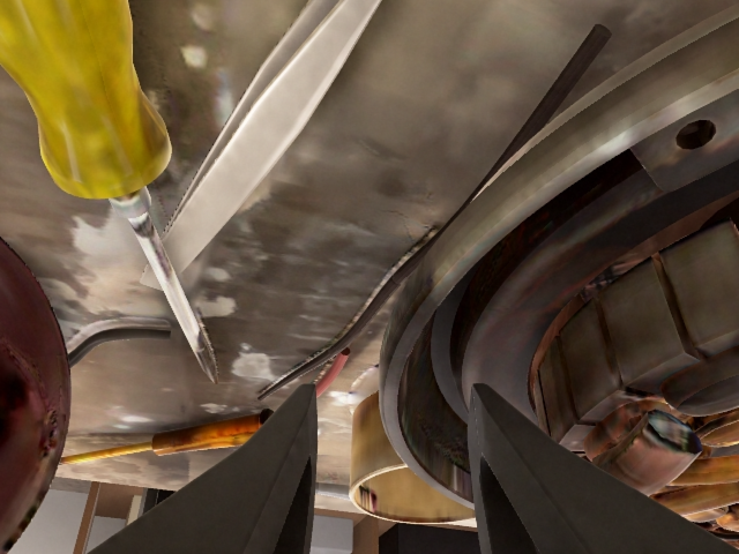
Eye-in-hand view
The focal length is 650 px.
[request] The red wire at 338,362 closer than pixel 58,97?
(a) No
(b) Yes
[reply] a
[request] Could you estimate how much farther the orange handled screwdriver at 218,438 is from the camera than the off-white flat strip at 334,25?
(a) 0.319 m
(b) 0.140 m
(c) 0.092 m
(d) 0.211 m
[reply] b
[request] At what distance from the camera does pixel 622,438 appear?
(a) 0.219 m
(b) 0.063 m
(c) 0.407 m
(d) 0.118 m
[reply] d
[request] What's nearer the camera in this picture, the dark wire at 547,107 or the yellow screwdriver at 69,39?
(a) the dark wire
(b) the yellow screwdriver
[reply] b
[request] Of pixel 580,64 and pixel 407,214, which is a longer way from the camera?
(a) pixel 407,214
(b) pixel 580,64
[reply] a
